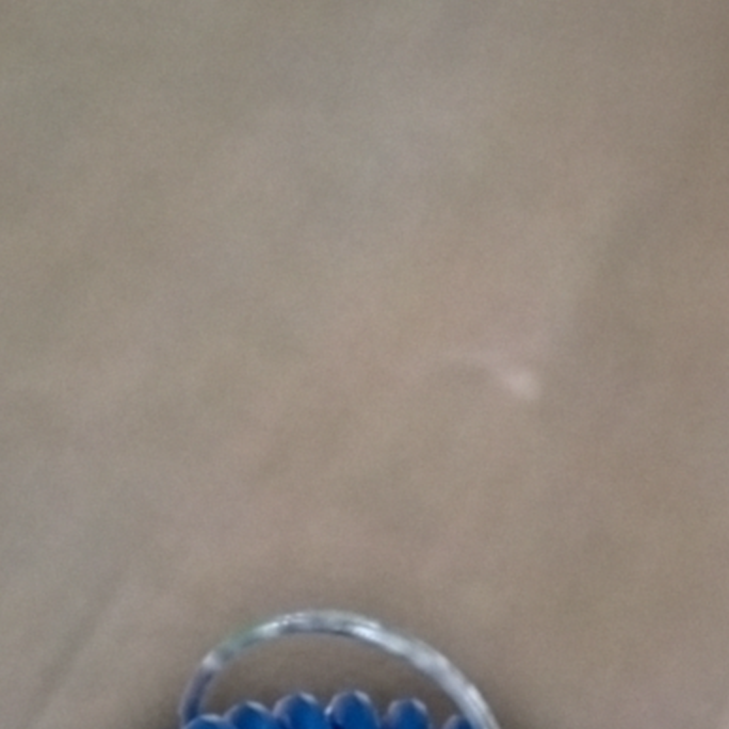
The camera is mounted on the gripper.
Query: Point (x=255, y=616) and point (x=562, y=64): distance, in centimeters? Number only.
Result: 6.3
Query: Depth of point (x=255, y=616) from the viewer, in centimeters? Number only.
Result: 12.8
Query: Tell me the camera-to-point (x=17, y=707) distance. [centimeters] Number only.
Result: 12.3
